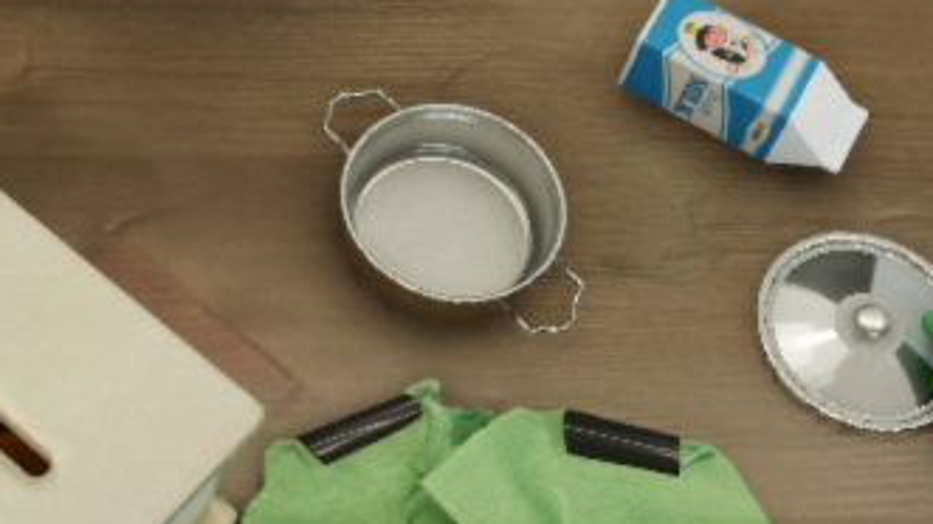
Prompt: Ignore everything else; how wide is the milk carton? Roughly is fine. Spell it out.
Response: five centimetres

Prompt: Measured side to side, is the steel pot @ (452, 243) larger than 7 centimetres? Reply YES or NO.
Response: YES

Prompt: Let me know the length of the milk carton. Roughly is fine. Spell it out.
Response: eleven centimetres

